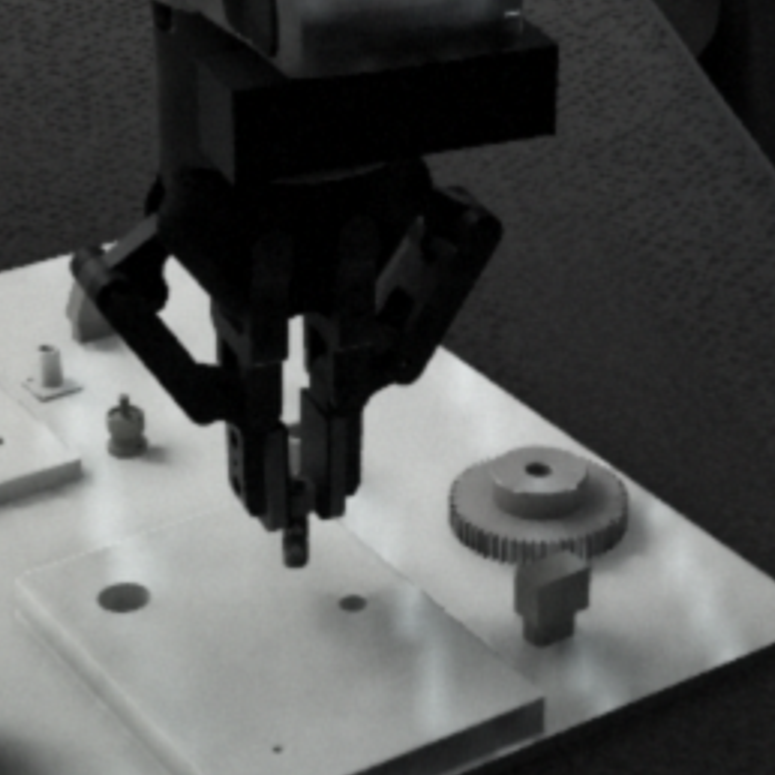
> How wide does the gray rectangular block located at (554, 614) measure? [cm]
2.4 centimeters
